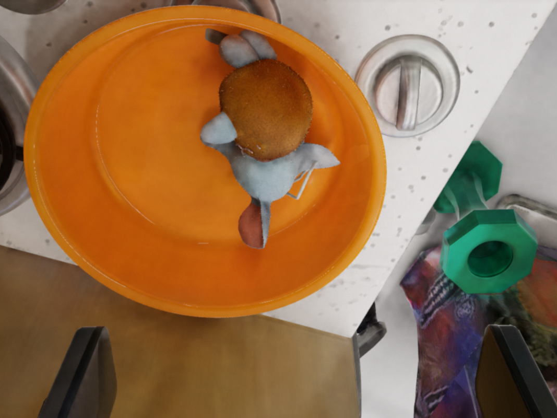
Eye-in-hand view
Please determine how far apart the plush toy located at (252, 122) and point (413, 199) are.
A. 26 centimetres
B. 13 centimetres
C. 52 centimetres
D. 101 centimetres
B.
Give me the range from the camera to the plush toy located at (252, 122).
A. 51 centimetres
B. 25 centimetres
B.
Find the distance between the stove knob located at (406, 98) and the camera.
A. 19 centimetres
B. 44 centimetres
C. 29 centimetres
C.
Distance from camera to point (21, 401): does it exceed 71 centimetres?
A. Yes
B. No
B.
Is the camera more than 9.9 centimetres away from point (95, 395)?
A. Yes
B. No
A.
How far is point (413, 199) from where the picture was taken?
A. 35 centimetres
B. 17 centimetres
A.
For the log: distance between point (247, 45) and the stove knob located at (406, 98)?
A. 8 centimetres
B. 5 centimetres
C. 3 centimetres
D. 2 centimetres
A.
